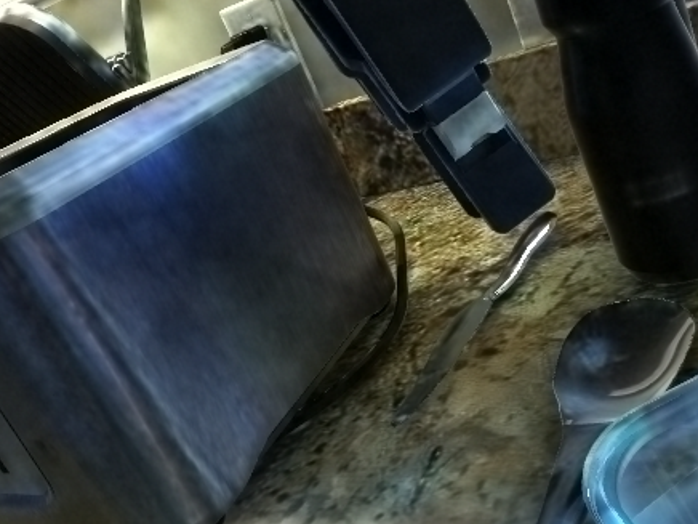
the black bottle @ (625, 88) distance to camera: 371 millimeters
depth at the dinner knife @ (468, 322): 471 millimeters
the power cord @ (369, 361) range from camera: 475 millimeters
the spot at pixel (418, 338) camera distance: 488 millimeters
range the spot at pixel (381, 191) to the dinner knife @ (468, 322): 337 millimeters
